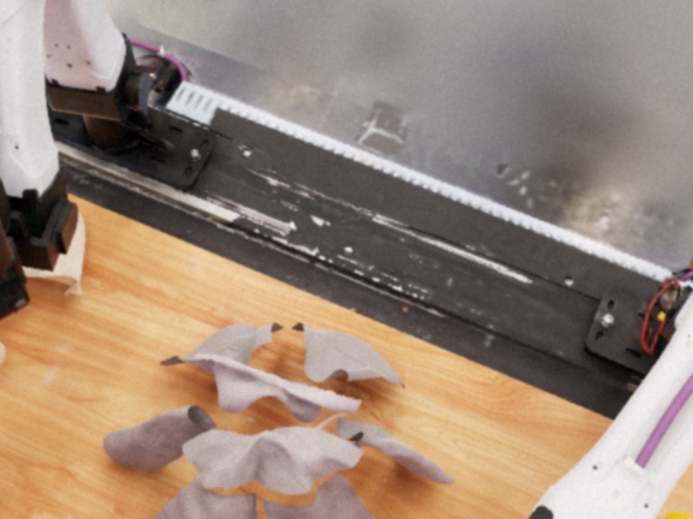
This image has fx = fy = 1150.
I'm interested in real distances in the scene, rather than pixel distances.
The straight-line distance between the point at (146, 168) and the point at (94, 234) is 8.3 centimetres.
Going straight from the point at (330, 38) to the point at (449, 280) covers 31.3 centimetres.
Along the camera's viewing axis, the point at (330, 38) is 125.6 centimetres out.
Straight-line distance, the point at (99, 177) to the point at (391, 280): 32.1 centimetres.
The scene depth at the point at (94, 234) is 114.7 centimetres.
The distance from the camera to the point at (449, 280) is 113.2 centimetres.
